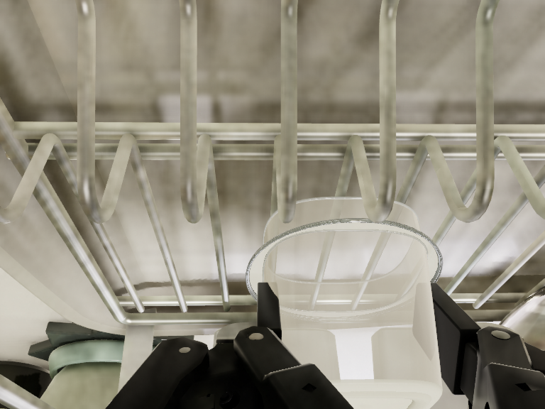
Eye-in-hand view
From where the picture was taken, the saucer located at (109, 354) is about 12 inches away.
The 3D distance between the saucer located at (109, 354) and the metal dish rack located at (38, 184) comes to 8 inches.
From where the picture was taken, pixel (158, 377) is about 4 inches away.
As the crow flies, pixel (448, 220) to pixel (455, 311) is 2 inches.
